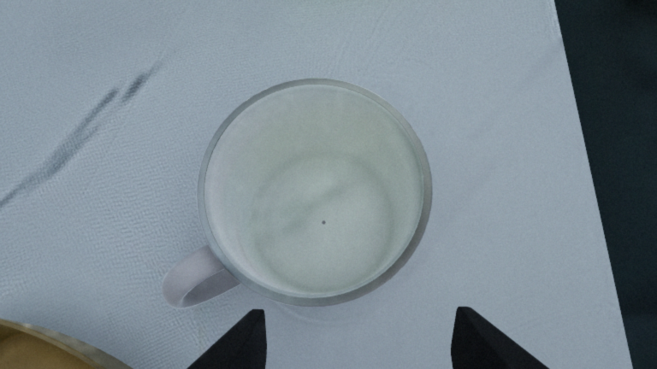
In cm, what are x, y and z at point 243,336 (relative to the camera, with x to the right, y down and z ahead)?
(-1.7, 3.0, 9.3)

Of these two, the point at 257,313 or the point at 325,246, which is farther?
the point at 325,246

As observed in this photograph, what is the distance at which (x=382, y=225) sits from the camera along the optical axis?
0.805 feet

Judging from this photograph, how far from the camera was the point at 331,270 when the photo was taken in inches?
9.47

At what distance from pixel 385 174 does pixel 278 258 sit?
0.071 m

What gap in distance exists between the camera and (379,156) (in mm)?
220

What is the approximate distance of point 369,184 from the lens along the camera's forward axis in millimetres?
251

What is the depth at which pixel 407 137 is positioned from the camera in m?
0.172

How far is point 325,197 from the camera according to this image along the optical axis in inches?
9.85

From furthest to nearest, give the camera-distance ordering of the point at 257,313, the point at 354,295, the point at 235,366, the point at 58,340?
1. the point at 58,340
2. the point at 354,295
3. the point at 257,313
4. the point at 235,366

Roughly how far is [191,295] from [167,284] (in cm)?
2.9

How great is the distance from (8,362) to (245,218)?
0.147 meters

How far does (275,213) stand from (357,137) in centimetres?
6.5

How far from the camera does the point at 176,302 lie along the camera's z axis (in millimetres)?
179

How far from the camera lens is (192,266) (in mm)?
169

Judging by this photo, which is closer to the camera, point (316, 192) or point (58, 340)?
point (58, 340)

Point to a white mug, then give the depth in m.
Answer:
(345, 181), 0.252 m

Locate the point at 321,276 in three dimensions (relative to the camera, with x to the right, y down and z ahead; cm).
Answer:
(-0.4, 4.8, 24.0)
